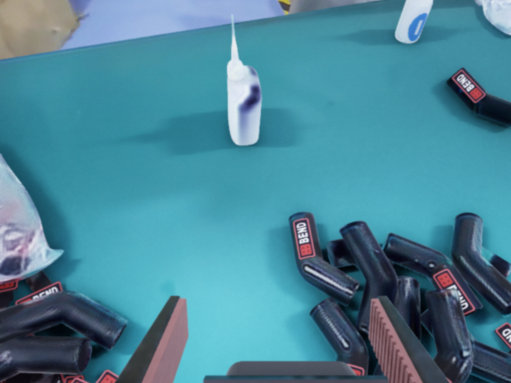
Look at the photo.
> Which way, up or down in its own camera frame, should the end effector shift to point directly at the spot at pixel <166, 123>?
up
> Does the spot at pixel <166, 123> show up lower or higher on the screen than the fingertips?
higher
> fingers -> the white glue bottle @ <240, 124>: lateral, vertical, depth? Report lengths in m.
0.031 left, then 0.068 up, then 0.201 forward
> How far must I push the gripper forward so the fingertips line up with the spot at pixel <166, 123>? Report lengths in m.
0.243
